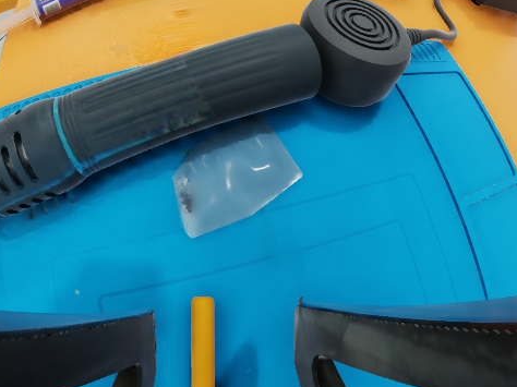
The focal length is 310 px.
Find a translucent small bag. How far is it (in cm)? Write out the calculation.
Pixel: (241, 153)
Edge pixels: (176, 204), (285, 147)
Span in the image = sqrt((285 - 176)^2 + (204 - 147)^2) = 123 px
Actual span: about 5.3 cm
Distance from the camera = focal length * actual span / span in the image = 310 * 5.3 / 123 = 13.4 cm
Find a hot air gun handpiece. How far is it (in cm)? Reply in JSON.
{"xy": [196, 91], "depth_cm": 10.6}
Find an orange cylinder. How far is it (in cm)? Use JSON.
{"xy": [200, 318], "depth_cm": 10.0}
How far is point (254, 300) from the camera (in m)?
0.110
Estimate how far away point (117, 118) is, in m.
0.101
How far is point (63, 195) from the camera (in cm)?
12.4
